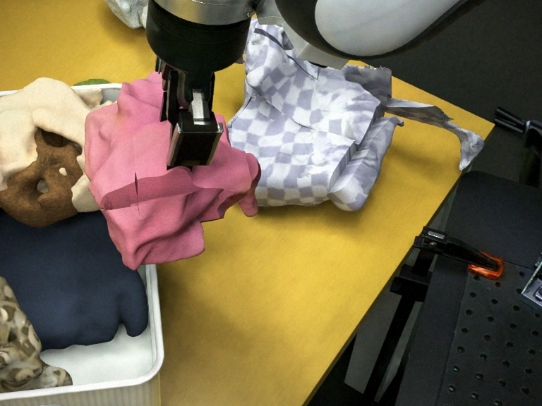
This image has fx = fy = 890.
1. Compute the depth of point (505, 229) in camera coordinates.
1) 522.4 cm
2) 242.4 cm
3) 52.2 cm
4) 112.5 cm
4
2. Next, the distance between point (428, 140) and point (474, 289).
1) 25.0 cm
2) 52.6 cm
1
3. Which has the larger depth value, point (416, 378) or point (428, 140)?
1) point (428, 140)
2) point (416, 378)
1
